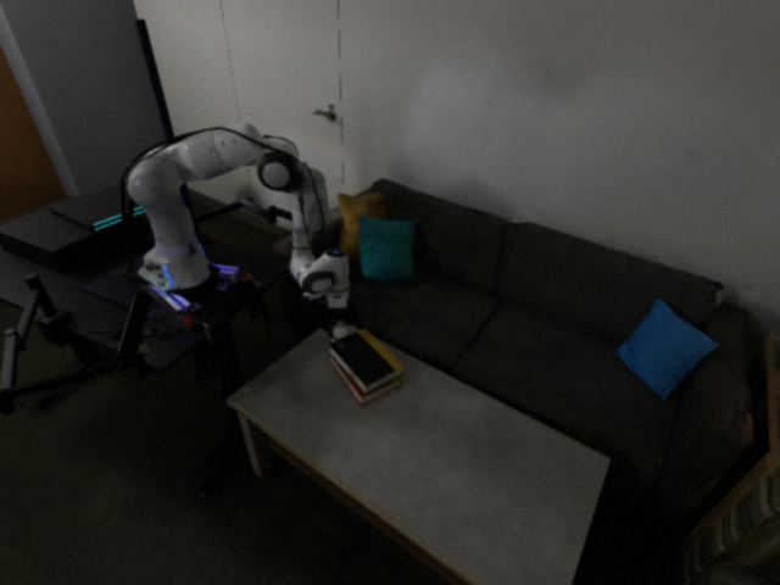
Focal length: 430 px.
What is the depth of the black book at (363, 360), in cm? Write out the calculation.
True span ≈ 16.4 cm
Edges: (348, 374), (382, 345)
Span in pixels = √((382 − 348)² + (374 − 345)²) = 45 px
Distance = focal length × true span ÷ span in pixels = 430 × 16.4 ÷ 45 = 156.7 cm
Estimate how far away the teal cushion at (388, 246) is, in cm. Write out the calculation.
True span ≈ 30.7 cm
Edges: (388, 219), (388, 283)
Span in pixels = 283 − 219 = 64 px
Distance = focal length × true span ÷ span in pixels = 430 × 30.7 ÷ 64 = 206.3 cm
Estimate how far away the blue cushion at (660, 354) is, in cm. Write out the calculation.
True span ≈ 25.7 cm
Edges: (641, 379), (686, 321)
Span in pixels = √((686 − 641)² + (379 − 321)²) = 73 px
Distance = focal length × true span ÷ span in pixels = 430 × 25.7 ÷ 73 = 151.4 cm
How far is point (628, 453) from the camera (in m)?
1.405
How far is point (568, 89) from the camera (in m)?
1.681
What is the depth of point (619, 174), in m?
1.719
